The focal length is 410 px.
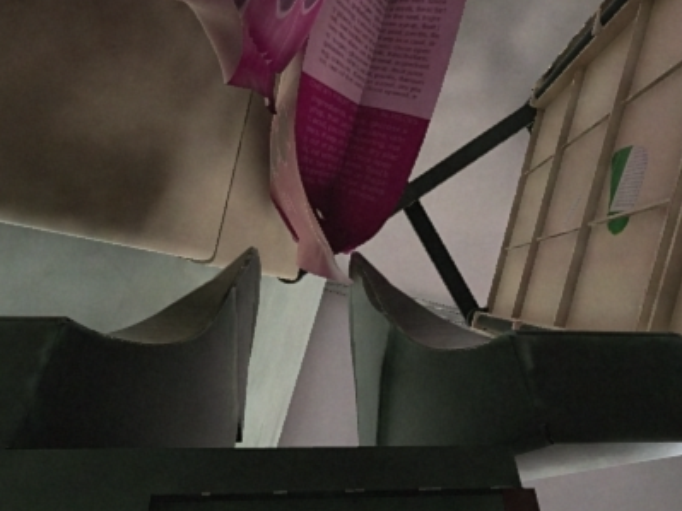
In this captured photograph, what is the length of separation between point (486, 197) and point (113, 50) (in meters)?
0.631

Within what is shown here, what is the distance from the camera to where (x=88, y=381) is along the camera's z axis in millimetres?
39

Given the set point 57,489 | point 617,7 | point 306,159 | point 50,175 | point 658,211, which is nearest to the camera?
point 57,489

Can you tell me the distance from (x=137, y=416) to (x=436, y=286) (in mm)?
918

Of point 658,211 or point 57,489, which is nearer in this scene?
point 57,489

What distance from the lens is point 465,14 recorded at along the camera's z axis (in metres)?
0.455

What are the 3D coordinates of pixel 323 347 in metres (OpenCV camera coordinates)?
(-0.042, 0.222, 0.932)

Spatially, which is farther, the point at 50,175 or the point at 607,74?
the point at 607,74

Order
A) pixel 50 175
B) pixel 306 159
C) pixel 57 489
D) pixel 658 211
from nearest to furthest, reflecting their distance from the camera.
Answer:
pixel 57 489 → pixel 50 175 → pixel 306 159 → pixel 658 211

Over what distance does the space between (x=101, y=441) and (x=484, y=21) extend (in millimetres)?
521

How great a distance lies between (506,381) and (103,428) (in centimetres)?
4.3

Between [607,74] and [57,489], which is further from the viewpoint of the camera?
[607,74]

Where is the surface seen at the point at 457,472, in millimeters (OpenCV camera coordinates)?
(9, 17, 30)

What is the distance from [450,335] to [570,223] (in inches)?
10.41

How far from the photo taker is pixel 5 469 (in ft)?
0.090

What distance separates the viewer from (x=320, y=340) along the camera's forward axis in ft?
3.084

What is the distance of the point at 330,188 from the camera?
0.516ft

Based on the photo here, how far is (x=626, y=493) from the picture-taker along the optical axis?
2.634ft

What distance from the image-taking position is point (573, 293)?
0.260 metres

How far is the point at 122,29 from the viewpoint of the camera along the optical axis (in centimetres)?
10.6

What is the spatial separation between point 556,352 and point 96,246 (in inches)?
6.39

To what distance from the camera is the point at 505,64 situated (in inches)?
19.18

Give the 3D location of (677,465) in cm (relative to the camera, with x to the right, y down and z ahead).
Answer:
(69.7, 44.2, 83.4)
